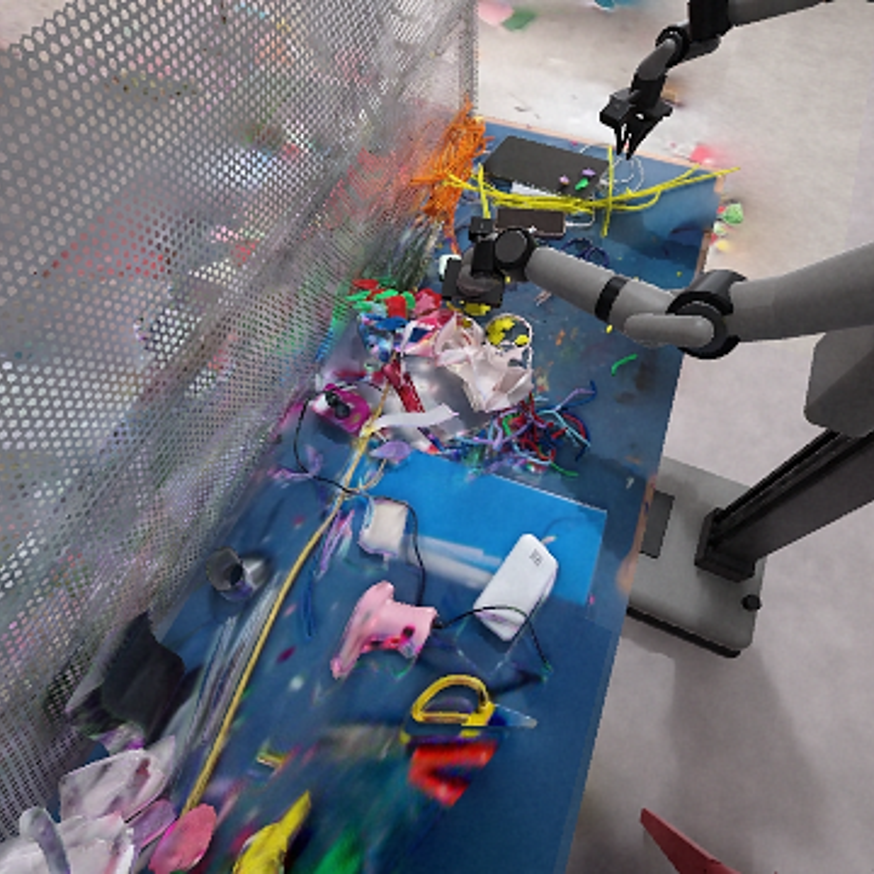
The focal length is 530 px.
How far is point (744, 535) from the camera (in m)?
1.251
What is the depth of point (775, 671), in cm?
150.5
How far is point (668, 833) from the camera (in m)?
1.189
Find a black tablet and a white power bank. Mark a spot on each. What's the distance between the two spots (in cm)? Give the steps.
Black tablet: pixel (523, 159), depth ≈ 120.4 cm
White power bank: pixel (511, 576), depth ≈ 76.1 cm
Gap across the image ≈ 83.3 cm
Depth gap = 120.4 - 76.1 = 44.3 cm
Distance = √(gap across the image² + depth gap²) = √(83.3² + 44.3²) = 94.3 cm
